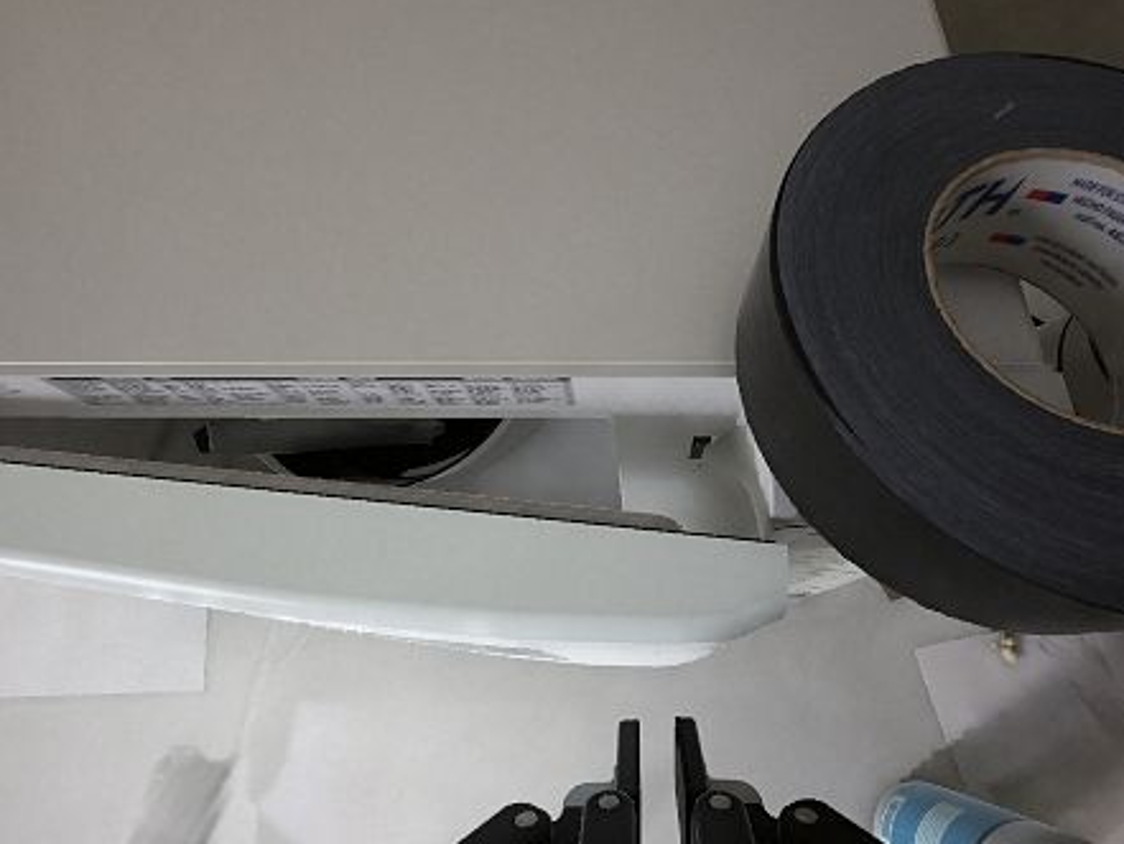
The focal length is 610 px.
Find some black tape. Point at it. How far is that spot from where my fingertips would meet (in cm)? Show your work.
Where the fingertips would meet: at (656, 751), depth ≈ 18.6 cm
Black tape: at (1097, 508), depth ≈ 12.2 cm
Ahead = object depth − fingertip depth = 12.2 − 18.6 = -6.4 cm
Right of the fingertips ≈ 8.4 cm
Down from the fingertips ≈ -8.6 cm
Total distance = √(ahead² + right² + down²) = √((-6.4)² + 8.4² + (-8.6)²) = 13.6 cm
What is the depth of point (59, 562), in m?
0.171
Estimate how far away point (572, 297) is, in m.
0.203
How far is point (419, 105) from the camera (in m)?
0.242
